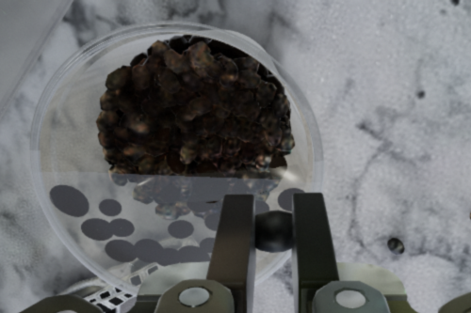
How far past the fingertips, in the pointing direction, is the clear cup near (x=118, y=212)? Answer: 5.2 cm.
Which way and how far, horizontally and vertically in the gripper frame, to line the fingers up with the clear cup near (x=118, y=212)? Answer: Left 5.4 cm / down 2.2 cm.
